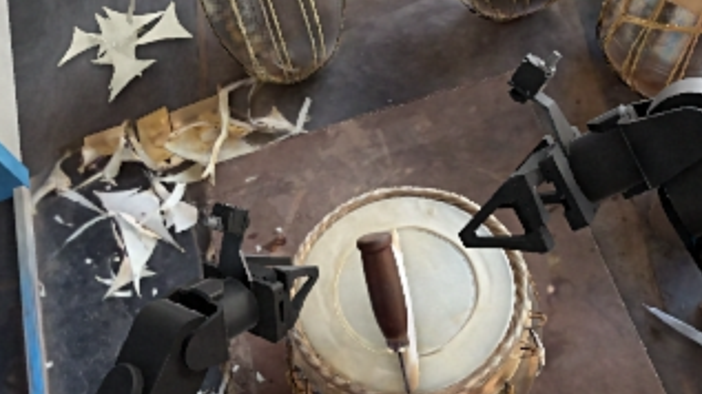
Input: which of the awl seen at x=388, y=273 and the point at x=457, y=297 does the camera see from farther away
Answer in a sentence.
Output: The point at x=457, y=297 is deeper.
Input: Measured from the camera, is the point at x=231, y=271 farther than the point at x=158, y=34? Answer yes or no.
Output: no
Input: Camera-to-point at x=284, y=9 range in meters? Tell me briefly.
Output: Estimated at 1.199 m.
